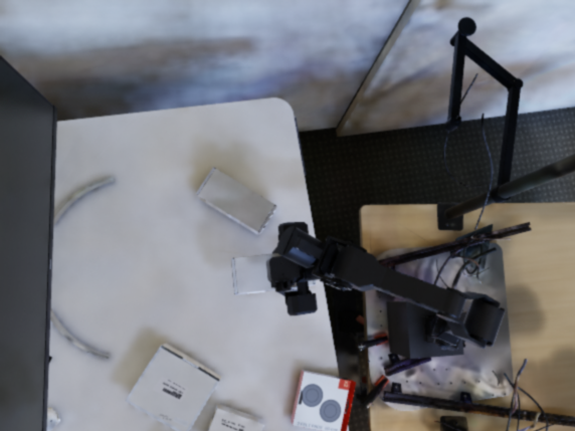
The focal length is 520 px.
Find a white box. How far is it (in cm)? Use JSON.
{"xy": [172, 404], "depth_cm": 110.3}
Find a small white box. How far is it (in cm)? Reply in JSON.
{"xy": [232, 422], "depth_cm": 114.2}
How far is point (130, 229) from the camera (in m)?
1.208
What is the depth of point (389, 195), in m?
2.295
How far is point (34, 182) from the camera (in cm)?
91.9
